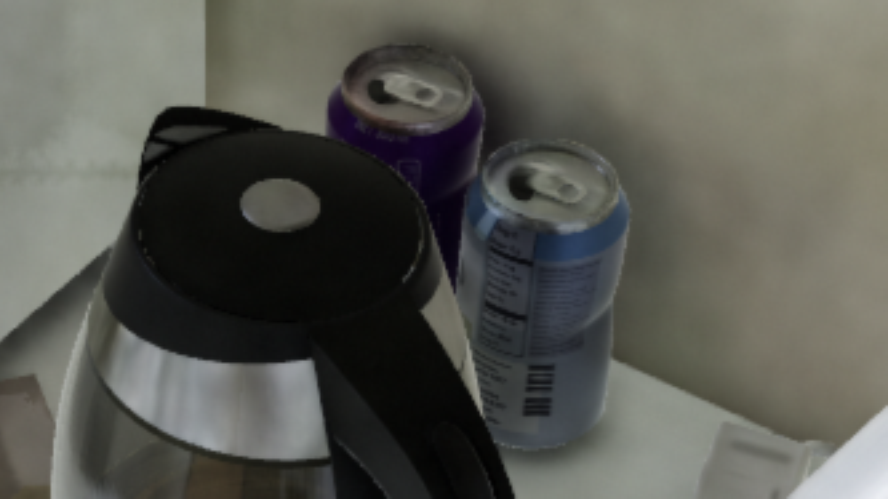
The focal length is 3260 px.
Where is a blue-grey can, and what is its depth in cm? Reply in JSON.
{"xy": [540, 241], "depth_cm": 128.1}
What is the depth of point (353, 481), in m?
1.10
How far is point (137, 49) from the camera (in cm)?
138.3
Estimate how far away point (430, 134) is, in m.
1.33
